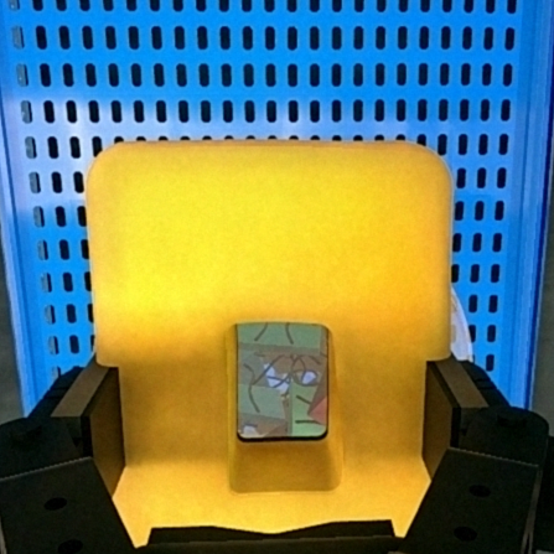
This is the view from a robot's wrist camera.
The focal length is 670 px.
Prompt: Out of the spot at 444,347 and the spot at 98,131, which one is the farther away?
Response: The spot at 98,131

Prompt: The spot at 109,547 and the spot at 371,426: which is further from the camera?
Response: The spot at 371,426

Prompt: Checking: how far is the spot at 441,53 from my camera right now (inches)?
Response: 8.9 in

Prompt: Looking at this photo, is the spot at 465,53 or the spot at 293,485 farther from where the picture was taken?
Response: The spot at 465,53

